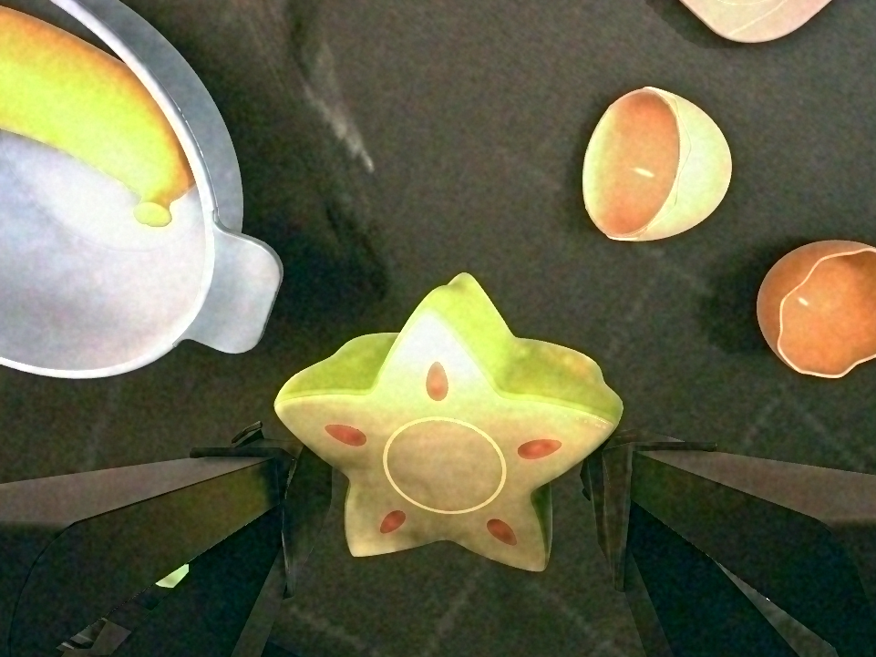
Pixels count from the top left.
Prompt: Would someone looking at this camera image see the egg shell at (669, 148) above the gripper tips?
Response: Yes.

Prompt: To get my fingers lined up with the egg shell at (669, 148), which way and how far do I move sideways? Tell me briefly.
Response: Something like 66 mm right.

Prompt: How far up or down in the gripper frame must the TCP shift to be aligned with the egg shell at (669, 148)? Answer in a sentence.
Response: Moving 45 mm up aligns it.

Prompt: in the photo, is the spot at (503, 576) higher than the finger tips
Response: No.

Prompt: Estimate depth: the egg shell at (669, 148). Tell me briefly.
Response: Depth: 215 mm.

